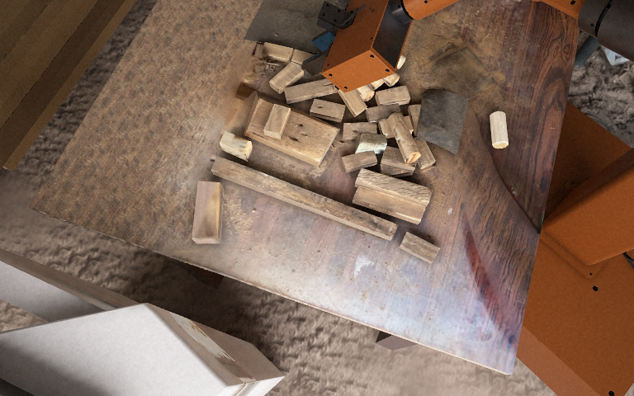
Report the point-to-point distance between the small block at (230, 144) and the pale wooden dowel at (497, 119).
37.1cm
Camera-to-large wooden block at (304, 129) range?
62.9cm
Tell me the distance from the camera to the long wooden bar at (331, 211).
58.8cm
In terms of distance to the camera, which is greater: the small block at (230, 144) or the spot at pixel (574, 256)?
the spot at pixel (574, 256)
